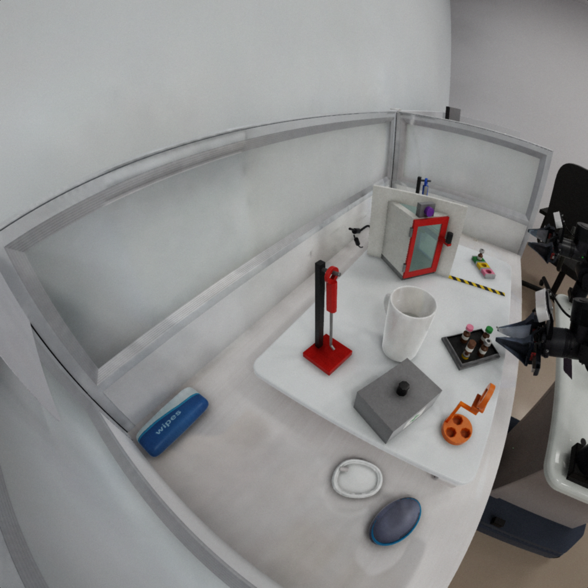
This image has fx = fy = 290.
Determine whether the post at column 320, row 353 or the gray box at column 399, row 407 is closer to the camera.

The gray box

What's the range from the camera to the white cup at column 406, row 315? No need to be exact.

17 inches

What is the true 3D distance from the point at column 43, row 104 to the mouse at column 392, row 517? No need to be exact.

30 inches

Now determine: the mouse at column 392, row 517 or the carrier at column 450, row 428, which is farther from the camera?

The carrier

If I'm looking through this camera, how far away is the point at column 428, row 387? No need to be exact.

16 inches

